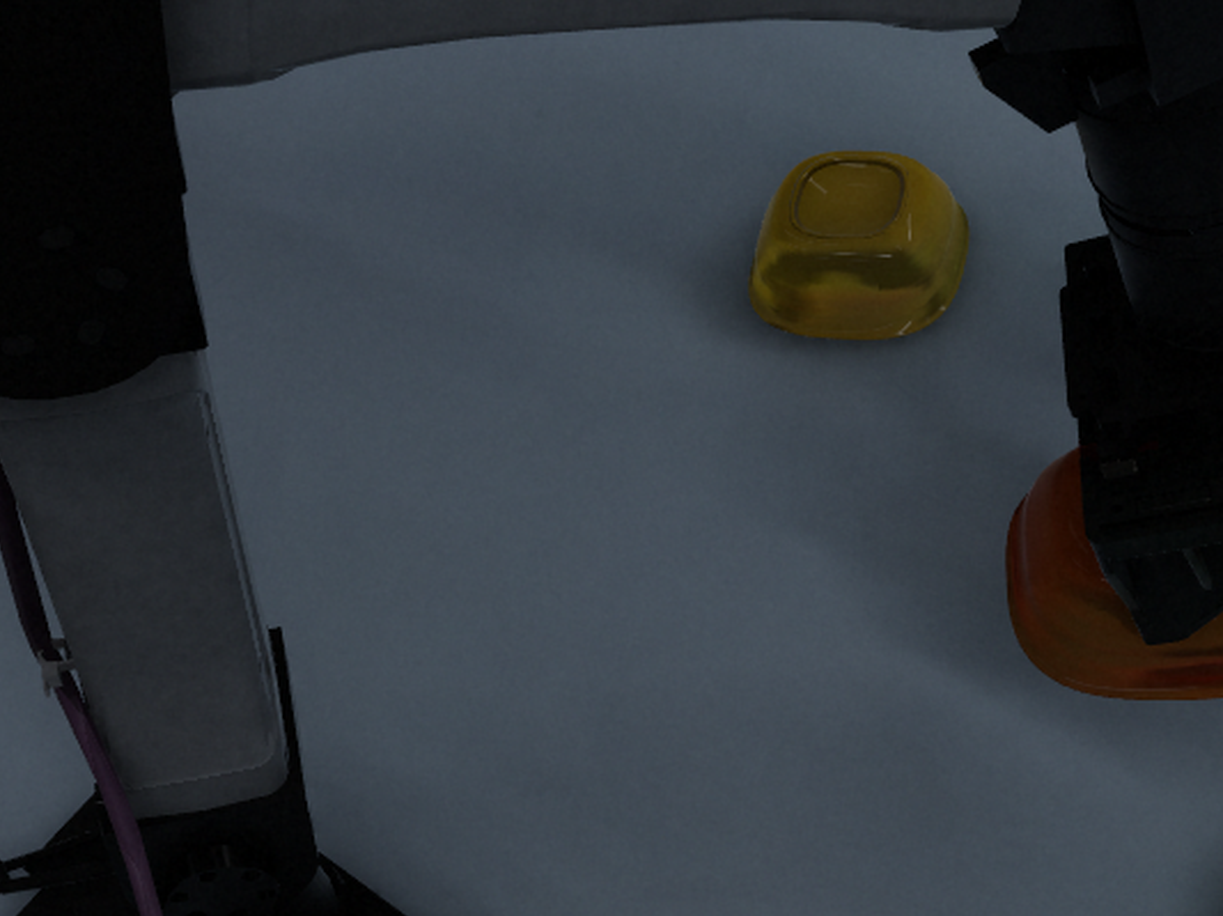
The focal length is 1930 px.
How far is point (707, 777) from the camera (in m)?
0.740
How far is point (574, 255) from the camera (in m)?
0.921
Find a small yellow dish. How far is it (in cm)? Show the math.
Pixel: (850, 242)
Endpoints: (757, 245), (968, 245)
Span in the image = 968 − 757 = 211 px
Actual span ≈ 9.5 cm
Depth = focal length × actual span / span in the image = 1930 × 9.5 / 211 = 86.9 cm
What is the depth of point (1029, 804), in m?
0.703
